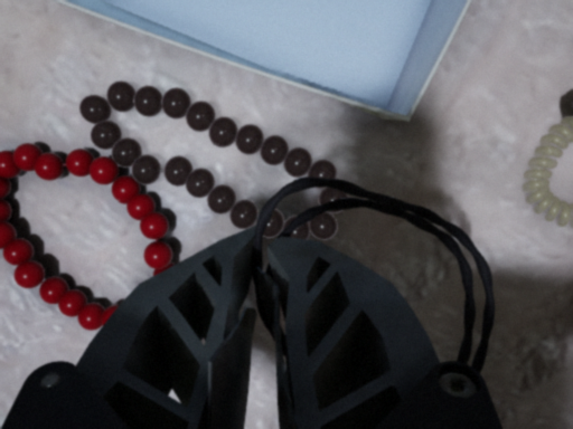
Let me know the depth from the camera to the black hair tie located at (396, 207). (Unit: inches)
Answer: 5.3
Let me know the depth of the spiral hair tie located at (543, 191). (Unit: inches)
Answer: 7.4
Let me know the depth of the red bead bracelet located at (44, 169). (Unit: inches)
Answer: 7.4
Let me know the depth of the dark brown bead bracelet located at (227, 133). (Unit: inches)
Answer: 7.3
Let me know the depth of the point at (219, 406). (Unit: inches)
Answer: 3.3
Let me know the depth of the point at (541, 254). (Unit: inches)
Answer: 7.8
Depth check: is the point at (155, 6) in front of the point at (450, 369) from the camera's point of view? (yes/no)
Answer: no
